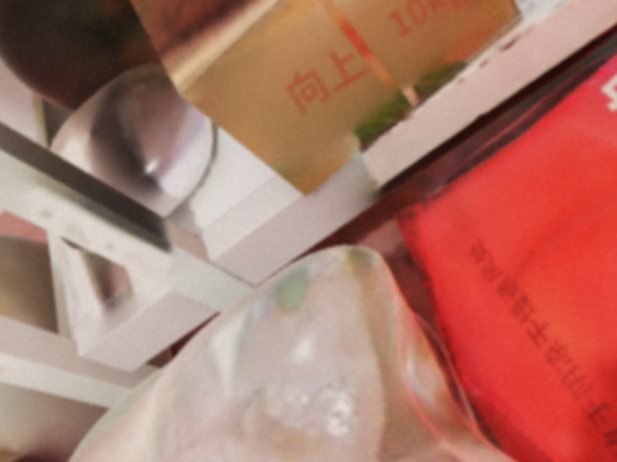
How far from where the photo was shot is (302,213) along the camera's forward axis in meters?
0.618

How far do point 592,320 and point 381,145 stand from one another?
0.752 feet

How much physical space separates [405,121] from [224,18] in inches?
7.52

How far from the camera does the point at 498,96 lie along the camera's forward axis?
23.09 inches

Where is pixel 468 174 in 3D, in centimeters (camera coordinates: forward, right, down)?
(59.4, 14.5, -5.2)

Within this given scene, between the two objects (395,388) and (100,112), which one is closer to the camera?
(395,388)

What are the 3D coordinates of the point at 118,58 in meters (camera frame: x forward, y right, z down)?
(0.743, -0.223, -0.202)

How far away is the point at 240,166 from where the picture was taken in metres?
0.655

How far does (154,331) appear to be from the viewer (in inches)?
26.91

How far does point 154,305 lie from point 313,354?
0.308 metres

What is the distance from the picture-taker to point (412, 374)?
427mm

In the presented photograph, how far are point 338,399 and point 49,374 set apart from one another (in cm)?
38.2

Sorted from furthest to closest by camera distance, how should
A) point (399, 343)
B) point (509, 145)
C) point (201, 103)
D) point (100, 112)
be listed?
1. point (100, 112)
2. point (509, 145)
3. point (201, 103)
4. point (399, 343)

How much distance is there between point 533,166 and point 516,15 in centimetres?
12.6

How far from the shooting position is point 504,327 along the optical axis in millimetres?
501

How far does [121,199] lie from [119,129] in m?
0.136

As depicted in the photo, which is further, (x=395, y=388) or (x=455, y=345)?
(x=455, y=345)

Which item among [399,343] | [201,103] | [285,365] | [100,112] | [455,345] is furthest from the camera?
[100,112]

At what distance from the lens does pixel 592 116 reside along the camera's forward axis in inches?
21.05

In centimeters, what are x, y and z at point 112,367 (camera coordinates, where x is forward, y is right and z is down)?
(70.8, -21.7, 15.1)

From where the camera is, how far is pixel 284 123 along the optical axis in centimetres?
51.5

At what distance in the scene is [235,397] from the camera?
1.254 feet

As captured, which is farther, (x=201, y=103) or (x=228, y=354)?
(x=201, y=103)
